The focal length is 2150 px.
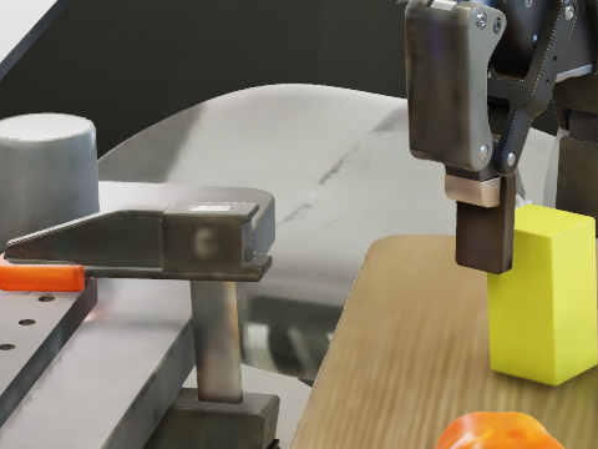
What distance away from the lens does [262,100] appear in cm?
203.4

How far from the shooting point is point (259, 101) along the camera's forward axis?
2028mm

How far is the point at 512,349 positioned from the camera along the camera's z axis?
2.700 feet

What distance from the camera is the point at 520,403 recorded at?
0.802 meters

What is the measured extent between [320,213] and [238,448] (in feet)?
2.839

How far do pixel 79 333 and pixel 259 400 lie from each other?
0.248ft

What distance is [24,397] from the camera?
761 millimetres

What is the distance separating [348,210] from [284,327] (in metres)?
0.225

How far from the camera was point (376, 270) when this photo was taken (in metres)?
0.950

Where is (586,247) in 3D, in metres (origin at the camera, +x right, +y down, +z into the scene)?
(0.109, 0.009, 0.817)

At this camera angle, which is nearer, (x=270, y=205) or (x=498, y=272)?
(x=498, y=272)

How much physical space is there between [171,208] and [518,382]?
0.487 feet

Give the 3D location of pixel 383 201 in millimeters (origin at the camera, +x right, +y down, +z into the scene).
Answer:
(68, -19, 1727)

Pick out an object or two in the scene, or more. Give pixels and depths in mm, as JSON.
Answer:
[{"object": "yellow block", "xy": [562, 327], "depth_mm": 813}]

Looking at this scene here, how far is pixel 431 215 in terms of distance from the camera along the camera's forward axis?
1.689 m

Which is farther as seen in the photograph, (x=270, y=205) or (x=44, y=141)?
(x=270, y=205)

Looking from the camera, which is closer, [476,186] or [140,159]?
[476,186]

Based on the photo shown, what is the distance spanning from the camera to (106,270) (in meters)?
0.825
